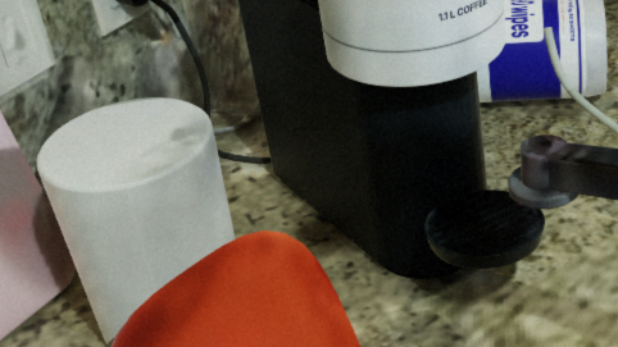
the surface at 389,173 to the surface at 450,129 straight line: 6.1 cm
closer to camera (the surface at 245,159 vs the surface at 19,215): The surface at 19,215
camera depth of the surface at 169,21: 110.3 cm
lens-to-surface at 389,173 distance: 82.1 cm
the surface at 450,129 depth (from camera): 80.3 cm
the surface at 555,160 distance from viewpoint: 62.7 cm
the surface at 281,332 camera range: 68.7 cm
